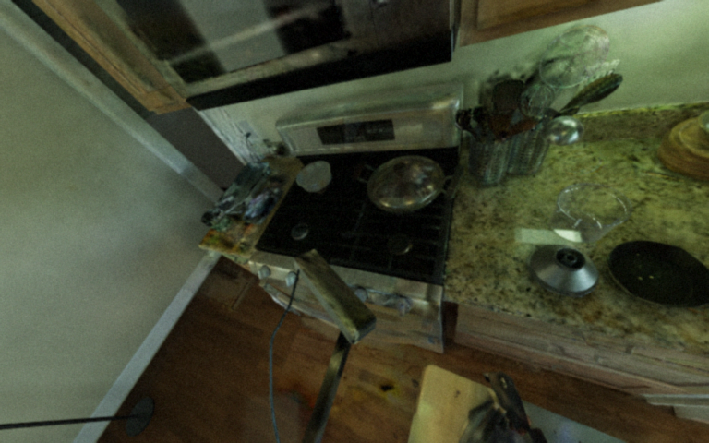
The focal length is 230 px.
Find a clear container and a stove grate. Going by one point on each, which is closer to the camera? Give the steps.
Clear container: pixel (595, 212), depth ≈ 62.6 cm
Stove grate: pixel (289, 193), depth ≈ 111.6 cm
Compare the depths: 62.6 < 111.6
Answer: clear container
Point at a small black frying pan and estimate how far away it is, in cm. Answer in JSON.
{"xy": [676, 272], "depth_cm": 51.3}
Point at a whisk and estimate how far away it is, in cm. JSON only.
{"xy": [536, 84], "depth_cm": 59.9}
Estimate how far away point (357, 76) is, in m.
0.48
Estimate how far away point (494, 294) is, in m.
0.61
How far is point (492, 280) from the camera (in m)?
0.63
